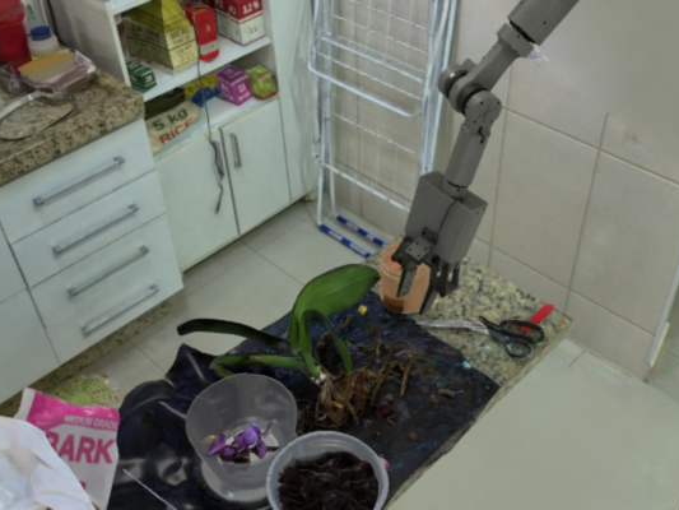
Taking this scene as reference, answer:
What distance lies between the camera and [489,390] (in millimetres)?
1172

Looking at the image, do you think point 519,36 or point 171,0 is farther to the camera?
point 171,0

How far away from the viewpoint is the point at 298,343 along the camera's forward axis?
3.891 feet

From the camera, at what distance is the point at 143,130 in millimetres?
2278

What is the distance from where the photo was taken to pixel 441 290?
45.12 inches

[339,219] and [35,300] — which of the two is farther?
[339,219]

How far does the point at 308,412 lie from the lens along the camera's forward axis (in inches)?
44.96

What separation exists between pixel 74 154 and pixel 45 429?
1.352 m

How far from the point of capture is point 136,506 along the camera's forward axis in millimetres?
1029

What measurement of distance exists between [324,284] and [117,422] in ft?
1.320

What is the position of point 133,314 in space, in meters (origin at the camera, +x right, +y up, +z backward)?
(-0.677, -0.195, -2.590)

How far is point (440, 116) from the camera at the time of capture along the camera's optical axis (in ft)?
8.074

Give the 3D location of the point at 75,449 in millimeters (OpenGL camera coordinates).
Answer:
(-321, -237, -961)

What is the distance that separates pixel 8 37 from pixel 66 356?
0.966m

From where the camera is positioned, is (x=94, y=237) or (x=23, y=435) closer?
(x=23, y=435)

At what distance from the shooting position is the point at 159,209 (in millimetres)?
2453

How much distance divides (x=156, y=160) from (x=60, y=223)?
45.5cm
